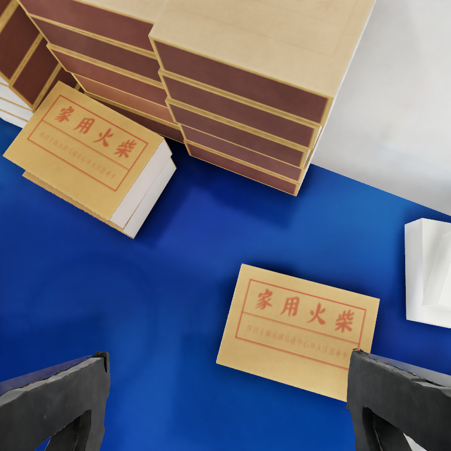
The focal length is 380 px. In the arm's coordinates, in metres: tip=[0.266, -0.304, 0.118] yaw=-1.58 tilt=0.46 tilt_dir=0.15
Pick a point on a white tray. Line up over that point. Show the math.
White tray: at (424, 231)
Spot straight below the gripper: (236, 358)
Gap right in the image: about 0.069 m
Gap up in the image: about 0.044 m
Image right, in the arm's axes = (cos(yaw), sin(yaw)) = (cos(-1.58), sin(-1.58)) = (-0.009, -1.000)
Image up, in the arm's axes = (-sin(yaw), cos(yaw)) = (1.000, -0.009)
Move = gap right * image right + gap up * image up = 0.069 * (-0.009, -1.000) + 0.044 * (1.000, -0.009) = (0.043, -0.069) m
New position = tip + move = (0.266, -0.304) + (0.043, -0.069) = (0.309, -0.373) m
Distance to move = sqrt(0.043^2 + (-0.069)^2) = 0.081 m
Lined up already (within 0.02 m)? 0.081 >= 0.02, so no
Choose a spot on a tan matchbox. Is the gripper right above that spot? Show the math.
Tan matchbox: at (283, 344)
Spot straight below the gripper: (236, 358)
Gap right in the image: about 0.016 m
Gap up in the image: about 0.004 m
Image right, in the arm's axes = (cos(yaw), sin(yaw)) = (cos(-1.58), sin(-1.58)) = (-0.009, -1.000)
Image up, in the arm's axes = (-sin(yaw), cos(yaw)) = (1.000, -0.009)
Move = gap right * image right + gap up * image up = 0.016 * (-0.009, -1.000) + 0.004 * (1.000, -0.009) = (0.004, -0.016) m
New position = tip + move = (0.266, -0.304) + (0.004, -0.016) = (0.270, -0.320) m
Distance to move = sqrt(0.004^2 + (-0.016)^2) = 0.016 m
Lined up (within 0.02 m)? 0.016 < 0.02, so yes
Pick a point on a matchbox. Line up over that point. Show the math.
Matchbox: at (148, 92)
Spot straight below the gripper: (236, 358)
Gap right in the image: about -0.029 m
Gap up in the image: about 0.091 m
Image right, in the arm's axes = (cos(yaw), sin(yaw)) = (cos(-1.58), sin(-1.58)) = (-0.009, -1.000)
Image up, in the arm's axes = (-sin(yaw), cos(yaw)) = (1.000, -0.009)
Move = gap right * image right + gap up * image up = -0.029 * (-0.009, -1.000) + 0.091 * (1.000, -0.009) = (0.091, 0.028) m
New position = tip + move = (0.266, -0.304) + (0.091, 0.028) = (0.357, -0.276) m
Distance to move = sqrt(0.091^2 + 0.028^2) = 0.095 m
Lined up already (within 0.02 m)? 0.095 >= 0.02, so no
